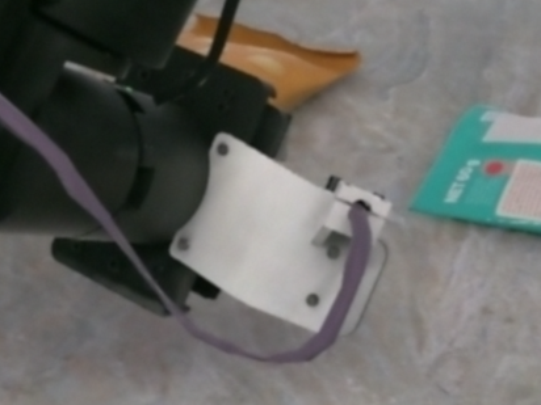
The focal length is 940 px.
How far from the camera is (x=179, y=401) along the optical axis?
0.46m

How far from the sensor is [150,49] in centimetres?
28.6

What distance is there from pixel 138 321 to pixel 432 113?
0.28 m

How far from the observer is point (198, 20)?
766mm

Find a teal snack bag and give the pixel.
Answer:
[532, 157]

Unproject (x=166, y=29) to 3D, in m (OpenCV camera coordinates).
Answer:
(-0.031, -0.052, 0.287)

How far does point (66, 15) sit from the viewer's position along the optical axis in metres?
0.27

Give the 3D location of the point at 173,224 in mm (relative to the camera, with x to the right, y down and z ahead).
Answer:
(-36, 8, 358)

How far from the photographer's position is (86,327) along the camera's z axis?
498 mm

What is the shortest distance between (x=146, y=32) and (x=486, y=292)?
29.9 centimetres

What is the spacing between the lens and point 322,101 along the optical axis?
68.5 centimetres

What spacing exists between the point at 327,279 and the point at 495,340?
16.9cm

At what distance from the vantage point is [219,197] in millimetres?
359

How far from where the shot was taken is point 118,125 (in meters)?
0.31

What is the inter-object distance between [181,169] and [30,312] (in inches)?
7.96
